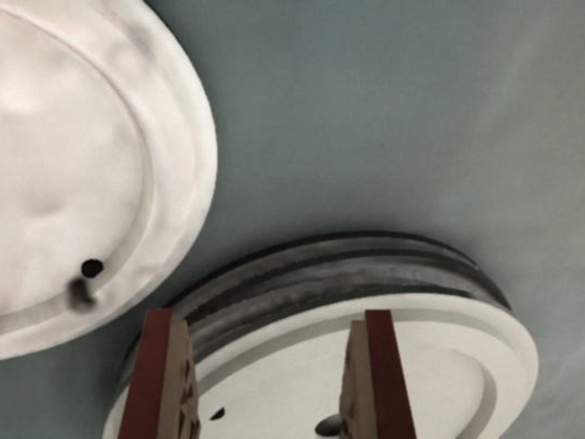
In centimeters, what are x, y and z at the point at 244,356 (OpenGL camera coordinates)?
(-0.9, -2.5, -14.1)

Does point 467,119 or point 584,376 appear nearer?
point 467,119

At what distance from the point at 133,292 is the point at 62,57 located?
0.050 m

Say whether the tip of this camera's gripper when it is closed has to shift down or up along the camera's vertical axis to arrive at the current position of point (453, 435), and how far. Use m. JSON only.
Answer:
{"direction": "down", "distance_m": 0.032}

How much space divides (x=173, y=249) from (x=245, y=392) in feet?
0.110

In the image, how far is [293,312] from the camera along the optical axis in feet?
0.453

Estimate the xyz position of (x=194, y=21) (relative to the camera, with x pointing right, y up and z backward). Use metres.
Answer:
(-0.015, 0.030, -0.114)

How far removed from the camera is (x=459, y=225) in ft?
0.532

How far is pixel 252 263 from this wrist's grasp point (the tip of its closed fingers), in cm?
3.9

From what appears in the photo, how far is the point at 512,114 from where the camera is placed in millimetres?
143

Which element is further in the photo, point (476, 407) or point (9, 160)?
point (476, 407)

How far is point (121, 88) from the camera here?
0.112 metres

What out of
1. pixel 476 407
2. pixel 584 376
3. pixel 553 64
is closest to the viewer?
pixel 553 64

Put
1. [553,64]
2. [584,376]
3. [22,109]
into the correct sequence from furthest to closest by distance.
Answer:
[584,376], [553,64], [22,109]

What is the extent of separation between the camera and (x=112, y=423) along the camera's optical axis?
15.7cm

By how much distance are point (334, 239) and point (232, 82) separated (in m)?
0.042

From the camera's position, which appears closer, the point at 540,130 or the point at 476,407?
the point at 540,130

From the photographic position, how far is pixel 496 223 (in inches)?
6.49

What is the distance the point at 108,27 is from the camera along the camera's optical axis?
105 mm

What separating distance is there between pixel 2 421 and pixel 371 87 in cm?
11.3

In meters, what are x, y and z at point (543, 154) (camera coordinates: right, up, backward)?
(0.050, 0.013, -0.153)

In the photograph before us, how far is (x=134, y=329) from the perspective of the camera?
0.161m

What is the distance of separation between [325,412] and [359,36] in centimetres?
8.4

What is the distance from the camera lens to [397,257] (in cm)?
15.1

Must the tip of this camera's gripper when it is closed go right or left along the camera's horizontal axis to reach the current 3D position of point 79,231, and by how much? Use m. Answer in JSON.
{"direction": "left", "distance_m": 0.034}

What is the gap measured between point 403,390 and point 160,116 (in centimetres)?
5.5

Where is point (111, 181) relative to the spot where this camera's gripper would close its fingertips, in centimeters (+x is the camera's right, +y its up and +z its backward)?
(-2.7, 2.8, -1.5)
